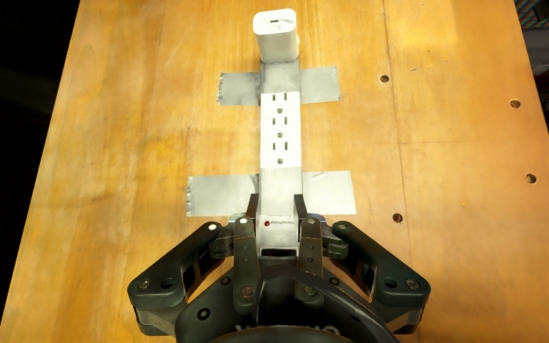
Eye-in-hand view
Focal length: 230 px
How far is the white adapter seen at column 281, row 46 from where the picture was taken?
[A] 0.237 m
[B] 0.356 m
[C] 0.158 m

A

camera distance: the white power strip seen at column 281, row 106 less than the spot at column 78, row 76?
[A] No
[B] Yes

B

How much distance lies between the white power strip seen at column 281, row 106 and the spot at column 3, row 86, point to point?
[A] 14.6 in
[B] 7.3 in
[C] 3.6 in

A

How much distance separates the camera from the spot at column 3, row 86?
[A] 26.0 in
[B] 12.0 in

B

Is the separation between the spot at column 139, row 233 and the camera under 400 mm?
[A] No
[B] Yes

B

